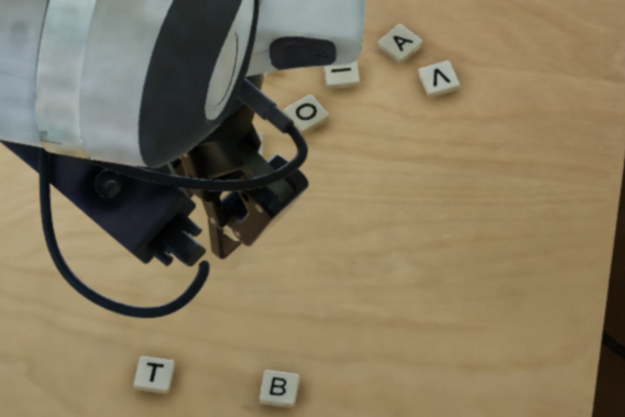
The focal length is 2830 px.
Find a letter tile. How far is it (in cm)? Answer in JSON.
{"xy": [407, 45], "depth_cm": 157.8}
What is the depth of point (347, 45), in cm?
128.7
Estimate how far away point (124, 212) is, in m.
1.271
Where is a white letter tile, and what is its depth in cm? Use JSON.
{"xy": [439, 75], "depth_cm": 156.6}
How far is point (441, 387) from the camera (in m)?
1.464
